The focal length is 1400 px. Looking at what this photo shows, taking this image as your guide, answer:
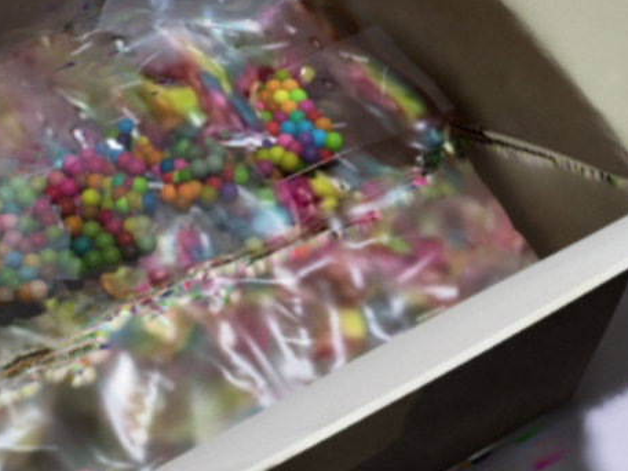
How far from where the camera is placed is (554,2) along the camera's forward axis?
487 millimetres

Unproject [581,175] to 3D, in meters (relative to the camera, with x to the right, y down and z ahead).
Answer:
(0.095, -0.021, 0.494)

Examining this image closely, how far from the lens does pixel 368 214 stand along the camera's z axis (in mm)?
537

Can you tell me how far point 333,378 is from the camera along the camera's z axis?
389 millimetres

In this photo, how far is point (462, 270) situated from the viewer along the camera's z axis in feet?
1.750

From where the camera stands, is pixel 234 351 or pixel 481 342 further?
pixel 234 351

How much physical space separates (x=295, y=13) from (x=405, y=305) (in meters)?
0.148

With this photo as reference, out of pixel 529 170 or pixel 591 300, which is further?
pixel 529 170

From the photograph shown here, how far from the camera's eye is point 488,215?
1.791ft

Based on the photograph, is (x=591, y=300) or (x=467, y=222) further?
(x=467, y=222)

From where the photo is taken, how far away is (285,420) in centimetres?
34.2

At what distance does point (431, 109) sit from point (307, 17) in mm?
79

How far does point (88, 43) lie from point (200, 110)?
7.7cm

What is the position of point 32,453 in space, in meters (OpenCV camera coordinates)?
(-0.099, 0.076, 0.495)

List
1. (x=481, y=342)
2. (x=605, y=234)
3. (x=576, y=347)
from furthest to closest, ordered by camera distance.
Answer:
(x=576, y=347)
(x=605, y=234)
(x=481, y=342)

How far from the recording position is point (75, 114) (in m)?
0.553

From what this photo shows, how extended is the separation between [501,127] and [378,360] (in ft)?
0.596

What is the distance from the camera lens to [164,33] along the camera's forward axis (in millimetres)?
578

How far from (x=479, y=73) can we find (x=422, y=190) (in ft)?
0.167

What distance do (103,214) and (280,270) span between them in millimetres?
69

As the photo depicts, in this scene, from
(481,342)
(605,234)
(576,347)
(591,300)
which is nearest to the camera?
(481,342)

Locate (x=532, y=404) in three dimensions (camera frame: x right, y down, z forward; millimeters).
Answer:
(87, 67, 557)

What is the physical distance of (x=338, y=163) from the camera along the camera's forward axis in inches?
21.88
